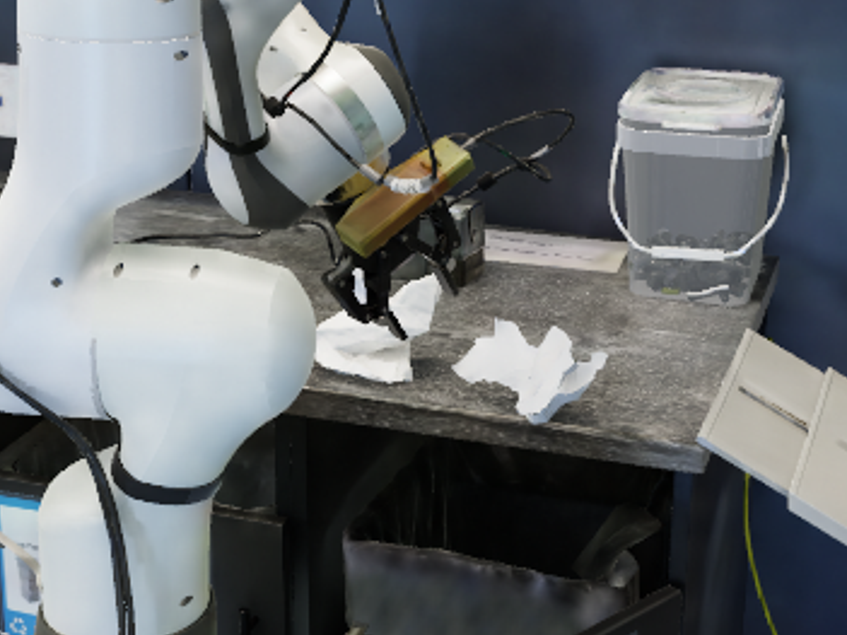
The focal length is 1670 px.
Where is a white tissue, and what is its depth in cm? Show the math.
Pixel: (556, 380)
Opposite edges: (491, 338), (581, 396)
Size in pixels = sqrt((581 - 491)**2 + (396 - 338)**2) = 107 px
Real size ~ 11.7 cm
Distance = focal length * real size / size in pixels = 1670 * 11.7 / 107 = 182.6 cm
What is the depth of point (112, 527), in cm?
102.6
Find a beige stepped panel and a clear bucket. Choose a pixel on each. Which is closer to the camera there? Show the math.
Beige stepped panel: at (742, 428), depth ~ 161.7 cm
Clear bucket: at (686, 228), depth ~ 206.0 cm
Comparison: 161.7 < 206.0
Closer to the camera: beige stepped panel
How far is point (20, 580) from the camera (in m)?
2.04
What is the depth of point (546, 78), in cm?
230.5
